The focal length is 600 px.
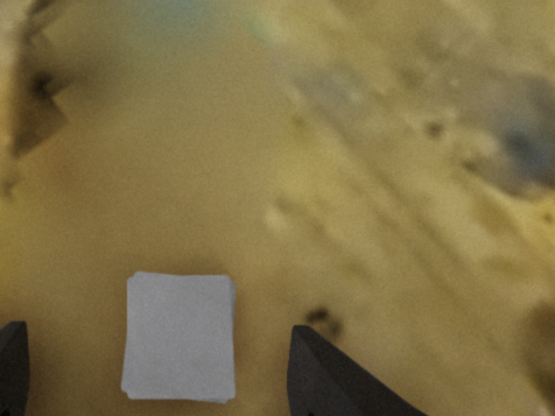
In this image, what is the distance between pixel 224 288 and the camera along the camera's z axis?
0.13m

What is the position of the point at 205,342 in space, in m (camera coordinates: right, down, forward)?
(-0.016, 0.027, 0.129)

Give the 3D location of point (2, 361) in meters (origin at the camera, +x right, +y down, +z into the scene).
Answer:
(-0.042, 0.024, 0.090)

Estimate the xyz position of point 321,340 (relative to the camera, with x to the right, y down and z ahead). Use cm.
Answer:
(0.6, 2.1, 10.7)

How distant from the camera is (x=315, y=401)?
3.97 inches

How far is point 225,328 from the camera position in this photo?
0.13 metres

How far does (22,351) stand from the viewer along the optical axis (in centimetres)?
10.4

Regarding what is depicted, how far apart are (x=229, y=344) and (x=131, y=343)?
2.0 cm

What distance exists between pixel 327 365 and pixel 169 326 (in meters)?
0.04

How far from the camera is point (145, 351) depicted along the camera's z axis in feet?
0.42

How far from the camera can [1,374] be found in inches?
3.53

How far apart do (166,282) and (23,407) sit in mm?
37

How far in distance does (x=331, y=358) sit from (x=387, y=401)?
0.01 metres

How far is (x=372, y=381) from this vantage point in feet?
0.30

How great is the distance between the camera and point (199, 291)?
13.0 centimetres

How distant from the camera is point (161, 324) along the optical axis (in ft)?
0.42
